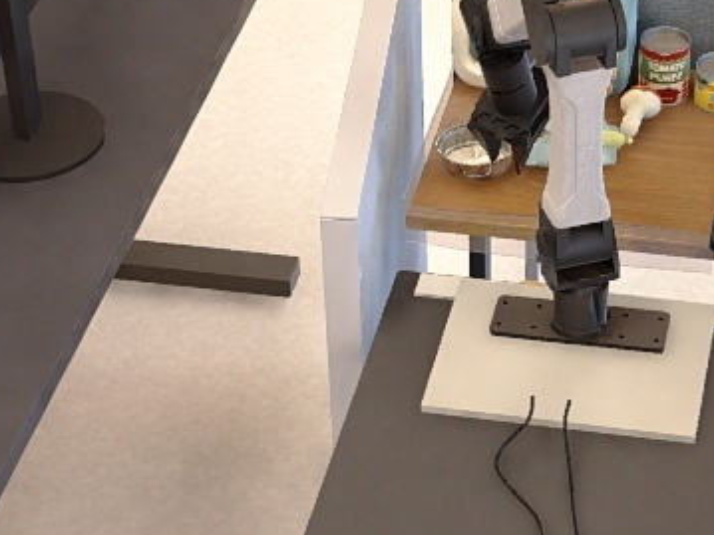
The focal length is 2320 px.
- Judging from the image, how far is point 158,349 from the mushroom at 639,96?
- About 1.10m.
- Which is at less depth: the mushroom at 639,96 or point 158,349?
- The mushroom at 639,96.
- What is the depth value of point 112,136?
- About 2.92m.
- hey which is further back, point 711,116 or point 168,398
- Point 168,398.
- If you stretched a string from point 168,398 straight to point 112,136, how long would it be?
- About 0.82m.
